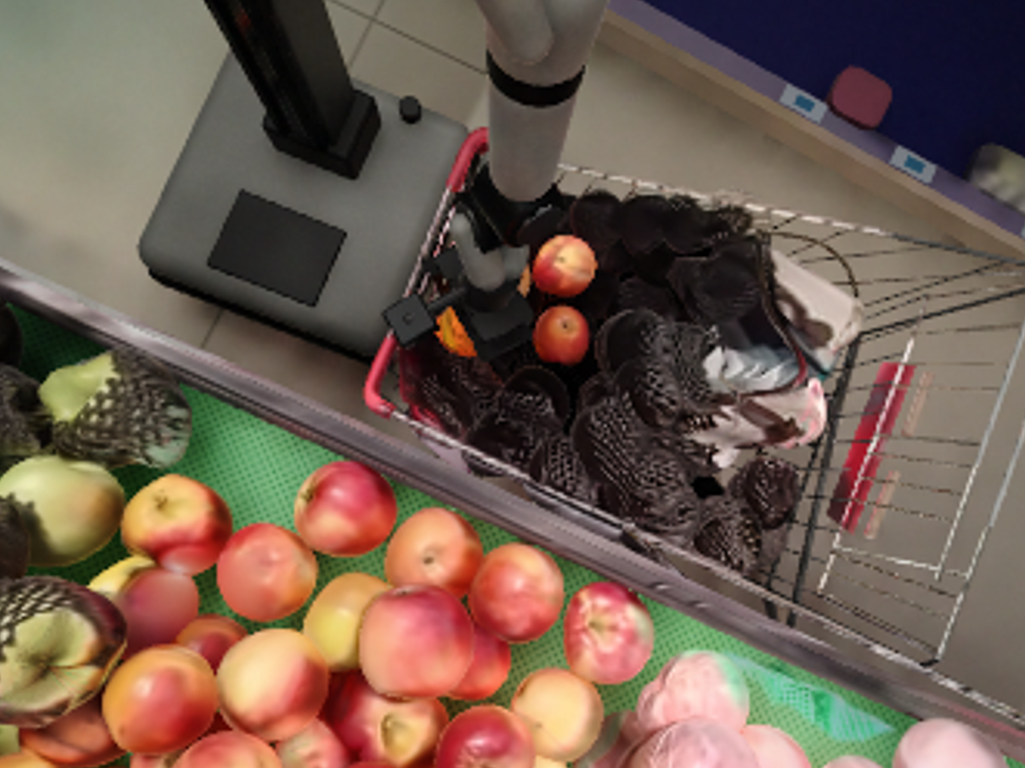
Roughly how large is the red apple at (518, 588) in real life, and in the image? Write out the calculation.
Physical size ≈ 7.4 cm
Endpoints: (495, 635), (538, 549)
Size in pixels = √((538 - 495)² + (635 - 549)²) = 96 px
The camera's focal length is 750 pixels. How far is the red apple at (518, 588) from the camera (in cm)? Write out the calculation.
Distance from the camera = focal length · physical size / size in pixels = 750 · 7.4 / 96 = 57.8 cm
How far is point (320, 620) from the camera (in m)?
0.553
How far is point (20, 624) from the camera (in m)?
0.452
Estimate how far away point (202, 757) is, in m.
0.478
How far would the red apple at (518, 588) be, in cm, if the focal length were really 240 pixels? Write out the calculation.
Distance from the camera = focal length · physical size / size in pixels = 240 · 7.4 / 96 = 18.5 cm
